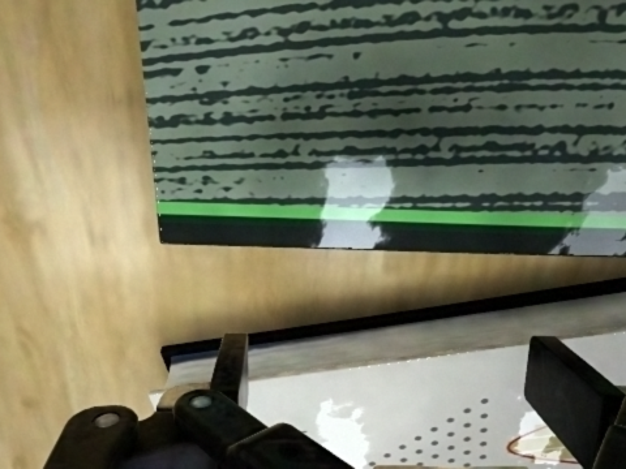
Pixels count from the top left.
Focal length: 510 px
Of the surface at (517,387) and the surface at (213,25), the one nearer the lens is the surface at (213,25).
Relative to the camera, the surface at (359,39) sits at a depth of 13.6 centimeters.
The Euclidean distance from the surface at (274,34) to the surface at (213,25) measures 1.6 centimeters.
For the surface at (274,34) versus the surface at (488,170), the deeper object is the surface at (488,170).
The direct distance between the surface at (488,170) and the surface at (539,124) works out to 1.9 centimeters.
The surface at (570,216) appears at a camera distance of 16.8 centimeters.
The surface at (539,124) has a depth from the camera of 15.2 centimeters.
